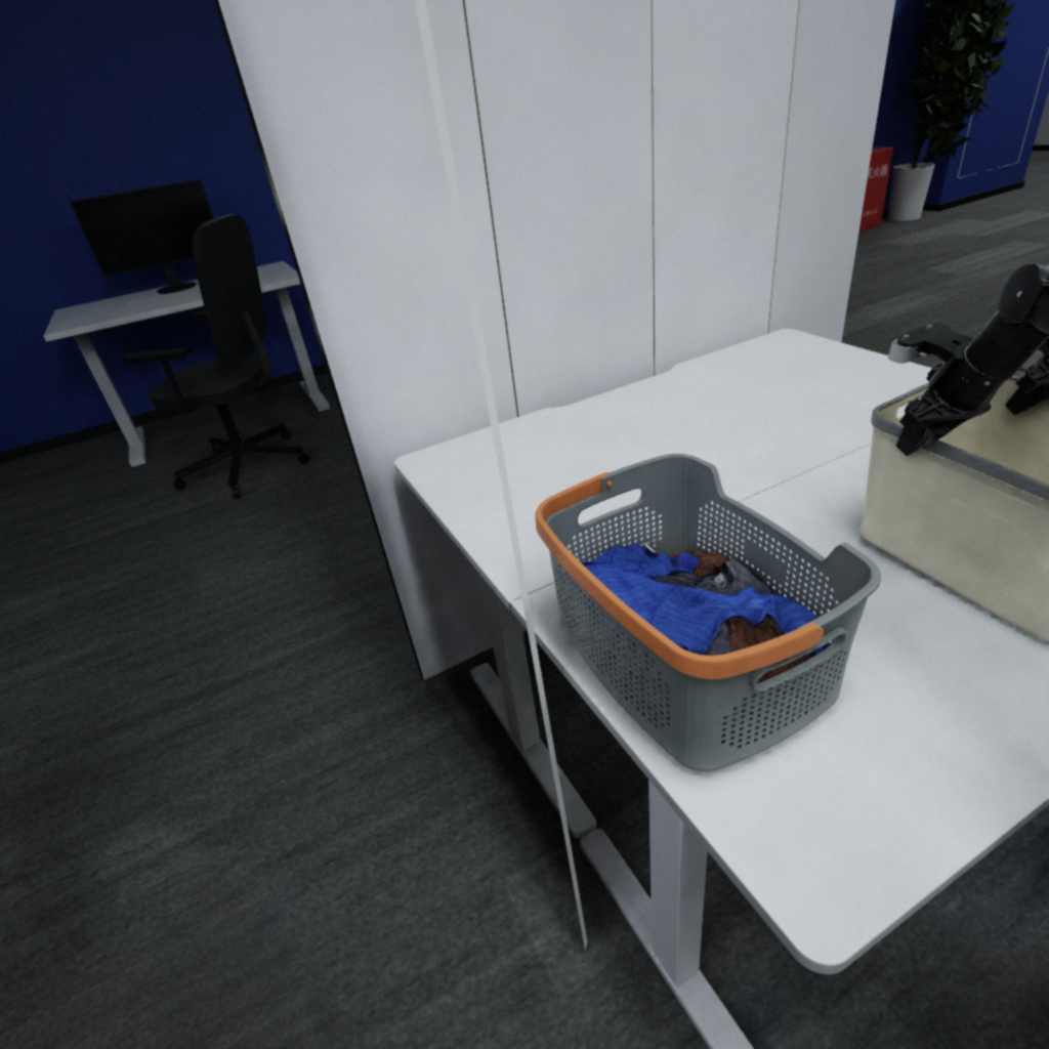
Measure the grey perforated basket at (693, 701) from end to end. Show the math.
Actual size ≈ 40.7 cm
Edge pixels: (535, 520), (838, 697)
Size in the image = √((838 − 535)² + (697 − 520)²) = 351 px
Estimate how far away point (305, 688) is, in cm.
193.4
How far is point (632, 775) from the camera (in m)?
1.567
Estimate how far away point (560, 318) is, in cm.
154.5
